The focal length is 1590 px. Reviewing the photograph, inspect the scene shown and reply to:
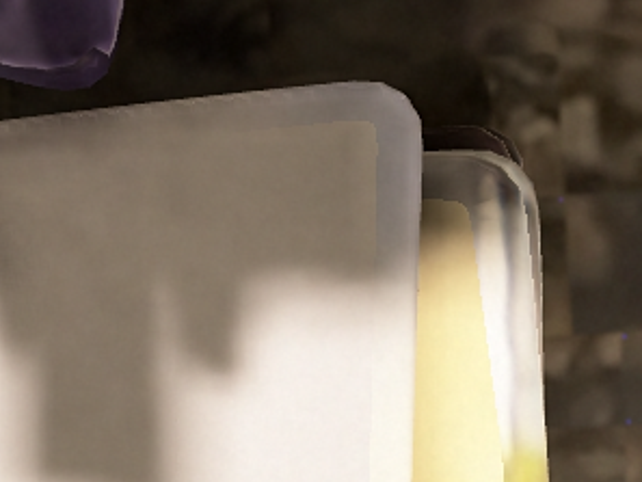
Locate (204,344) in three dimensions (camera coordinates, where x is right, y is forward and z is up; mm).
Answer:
(-17, 228, -15)

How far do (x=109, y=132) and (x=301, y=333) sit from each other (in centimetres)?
4.0

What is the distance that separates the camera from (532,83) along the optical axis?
0.301m

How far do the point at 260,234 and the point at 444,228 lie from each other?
27mm

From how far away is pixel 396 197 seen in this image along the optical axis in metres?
0.225

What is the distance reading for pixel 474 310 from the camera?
0.762ft

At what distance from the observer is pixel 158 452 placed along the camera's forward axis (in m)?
0.230

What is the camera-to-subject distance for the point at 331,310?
0.226 metres

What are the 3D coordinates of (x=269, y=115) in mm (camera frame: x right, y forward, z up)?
(-7, 226, 18)

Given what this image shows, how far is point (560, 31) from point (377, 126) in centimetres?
8.7

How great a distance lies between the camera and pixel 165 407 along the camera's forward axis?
0.230m

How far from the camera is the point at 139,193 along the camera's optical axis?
228 mm

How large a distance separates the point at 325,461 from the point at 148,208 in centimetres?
4.4

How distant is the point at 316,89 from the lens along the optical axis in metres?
0.226

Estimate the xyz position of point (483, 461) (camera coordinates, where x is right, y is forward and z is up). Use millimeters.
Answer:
(24, 235, -32)

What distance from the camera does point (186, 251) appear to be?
0.228 m
